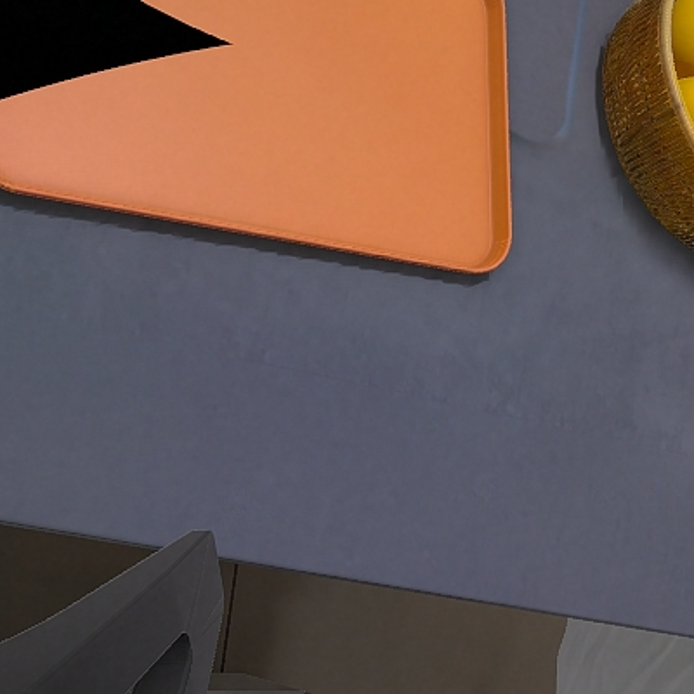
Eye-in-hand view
In the wrist camera view, aligning the jaws with the surface at (92, 87) takes a move of 19.4 cm to the left and 0.1 cm up.
Centering the tool tip on the surface at (177, 162) calls for a sideways translation of 15.9 cm to the left.
The surface at (325, 181) lies to the gripper's left.
Depth-wise, along the approach, the surface at (92, 87) lies in front of the fingers by 34.3 cm.
